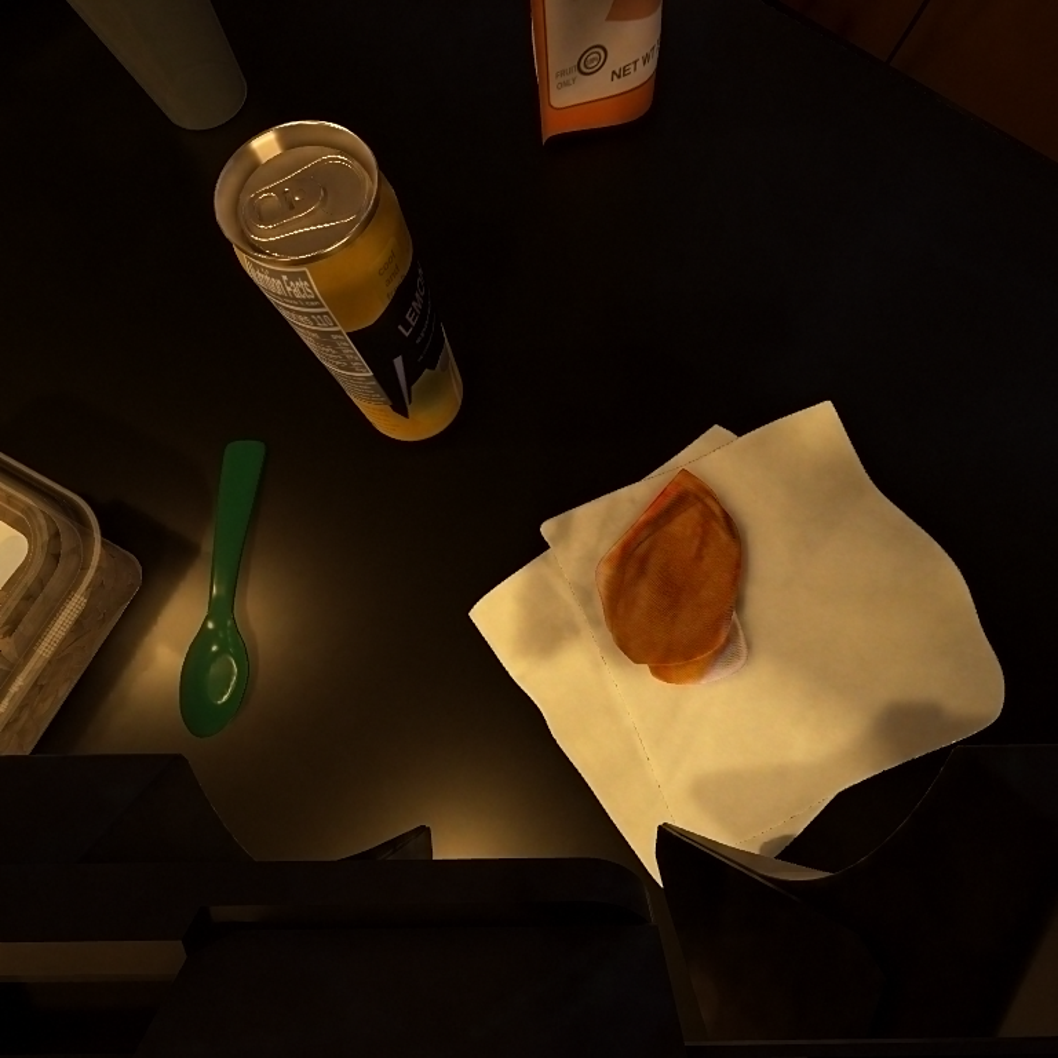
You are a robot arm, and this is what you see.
Query: how wide would u say the flat oval food at pixel <682, 628> is
Options: 2.7 inches | 4.6 inches | 7.7 inches
Result: 2.7 inches
Query: I need the width of the yellow black drink can.
Options: 1.1 inches | 2.0 inches
Result: 2.0 inches
Query: Which is closer: the yellow black drink can, the flat oval food at pixel <682, 628>?
Options: the yellow black drink can | the flat oval food
Result: the yellow black drink can
Query: Tell me the distance from the camera to the white paper.
Options: 5.0 inches | 10.2 inches
Result: 10.2 inches
Query: Please tell me the depth of the green spoon as seen from the camera.
Options: 2.9 inches | 1.6 inches | 10.5 inches | 5.6 inches
Result: 10.5 inches
